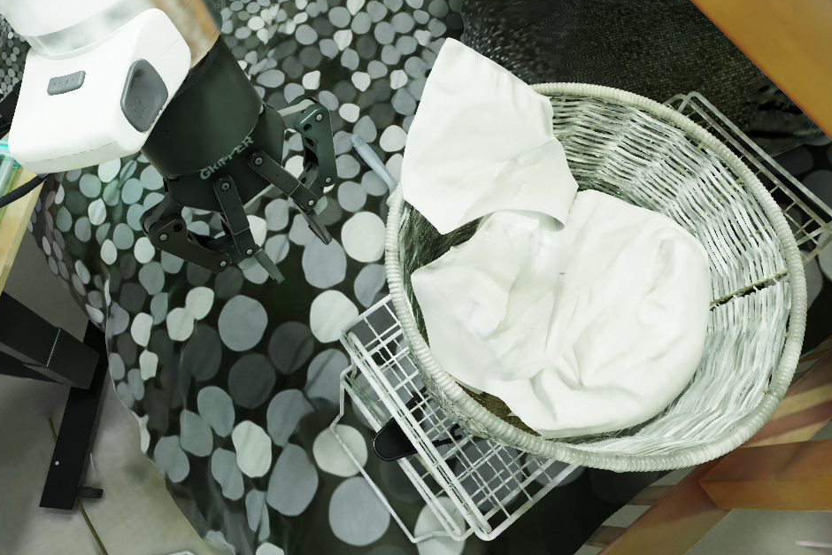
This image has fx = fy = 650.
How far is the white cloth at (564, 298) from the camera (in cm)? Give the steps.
Real size: about 25.7 cm
Opposite edges: (405, 147), (671, 401)
Apparent size = sqrt((671 - 405)^2 + (401 - 147)^2) = 368 px
Distance from the camera = focal length * real size / apparent size = 650 * 25.7 / 368 = 45.4 cm
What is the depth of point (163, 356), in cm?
107.2
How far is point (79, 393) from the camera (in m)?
1.617
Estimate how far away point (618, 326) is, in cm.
45.5
